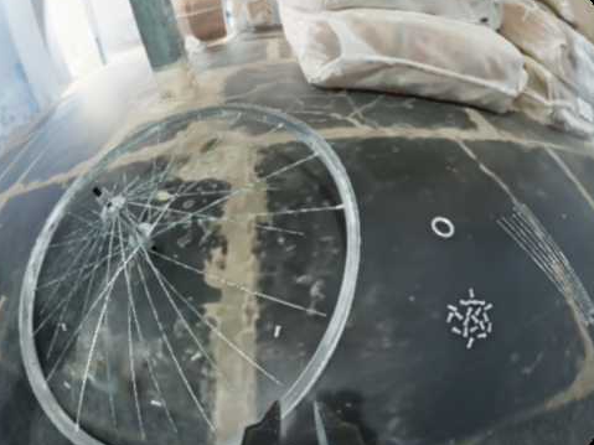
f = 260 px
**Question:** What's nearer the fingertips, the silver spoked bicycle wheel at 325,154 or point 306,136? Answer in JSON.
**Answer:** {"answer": "silver spoked bicycle wheel"}

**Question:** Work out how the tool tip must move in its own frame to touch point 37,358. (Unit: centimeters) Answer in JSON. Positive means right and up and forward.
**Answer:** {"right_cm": -40.7, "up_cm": -11.4, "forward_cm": 14.5}

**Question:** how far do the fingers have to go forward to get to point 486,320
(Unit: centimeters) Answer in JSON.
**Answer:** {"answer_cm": 14.5}

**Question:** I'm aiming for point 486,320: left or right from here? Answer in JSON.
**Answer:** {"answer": "right"}

